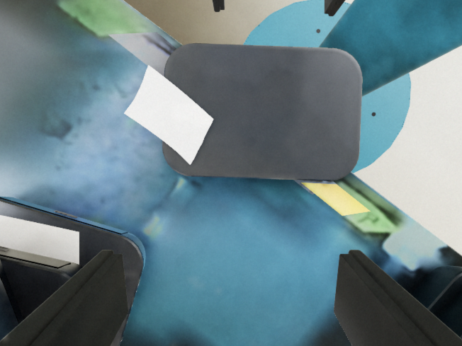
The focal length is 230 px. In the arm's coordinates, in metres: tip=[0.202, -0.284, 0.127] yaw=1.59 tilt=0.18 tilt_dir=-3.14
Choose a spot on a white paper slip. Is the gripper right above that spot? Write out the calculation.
White paper slip: pixel (13, 228)
Spot straight below the gripper: (229, 206)
Error right in the picture ≈ -0.177 m
Error up in the picture ≈ -0.013 m
Picture right, in the arm's axes = (cos(yaw), sin(yaw)) = (cos(1.59), sin(1.59)) = (-0.019, 1.000)
Picture up, in the arm's axes = (-sin(yaw), cos(yaw)) = (-1.000, -0.019)
Move = error right × picture right + error up × picture up = -0.177 × (-0.019, 1.000) + (-0.013) × (-1.000, -0.019) = (0.016, -0.177) m
Target = tip + move = (0.202, -0.284) + (0.016, -0.177) = (0.218, -0.461) m
Length of the move = √(0.016² + (-0.177)²) = 0.178 m
Lined up (within 0.02 m)? 0.178 ≥ 0.02, so no
